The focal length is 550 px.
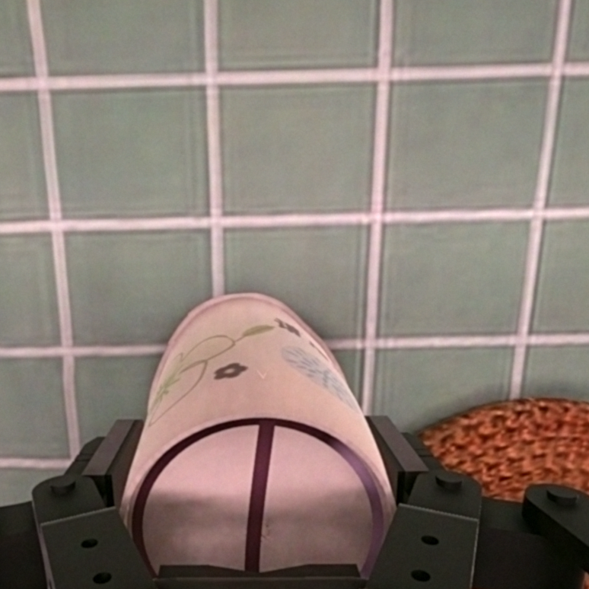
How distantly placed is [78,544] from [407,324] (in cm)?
12.6

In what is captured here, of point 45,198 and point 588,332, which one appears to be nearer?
point 45,198

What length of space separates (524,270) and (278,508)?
117mm

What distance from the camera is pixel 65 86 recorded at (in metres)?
0.157

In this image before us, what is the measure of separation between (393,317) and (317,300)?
24 millimetres

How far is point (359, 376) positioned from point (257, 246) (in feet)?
0.173

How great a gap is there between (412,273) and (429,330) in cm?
1.9

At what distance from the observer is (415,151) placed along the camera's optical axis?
17.1cm

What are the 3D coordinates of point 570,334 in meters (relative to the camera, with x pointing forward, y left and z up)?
(0.183, -0.086, -0.014)

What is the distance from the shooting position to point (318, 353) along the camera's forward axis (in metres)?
0.141

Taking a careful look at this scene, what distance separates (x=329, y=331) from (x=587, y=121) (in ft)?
0.305

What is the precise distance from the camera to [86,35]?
156 millimetres

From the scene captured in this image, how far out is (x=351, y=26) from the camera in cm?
16.4

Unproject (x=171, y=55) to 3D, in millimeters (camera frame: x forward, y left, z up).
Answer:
(159, 35, 65)

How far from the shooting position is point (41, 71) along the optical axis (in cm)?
15.6

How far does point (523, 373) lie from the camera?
18.4 centimetres

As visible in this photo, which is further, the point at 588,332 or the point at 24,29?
the point at 588,332

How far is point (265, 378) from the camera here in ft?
0.348

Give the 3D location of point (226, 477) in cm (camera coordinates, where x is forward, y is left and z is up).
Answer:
(9.8, 1.3, -3.4)

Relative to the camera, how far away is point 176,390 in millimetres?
114
